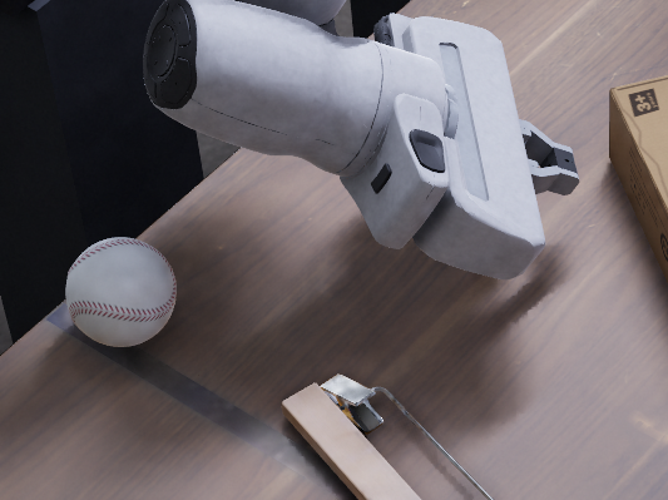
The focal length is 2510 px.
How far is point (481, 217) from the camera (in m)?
1.545
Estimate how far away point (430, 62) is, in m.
1.593
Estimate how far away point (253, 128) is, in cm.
153.4
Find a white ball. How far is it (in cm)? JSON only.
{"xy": [118, 282], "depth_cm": 160.7}
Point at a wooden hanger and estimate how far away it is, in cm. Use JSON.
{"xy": [312, 404], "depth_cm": 159.6}
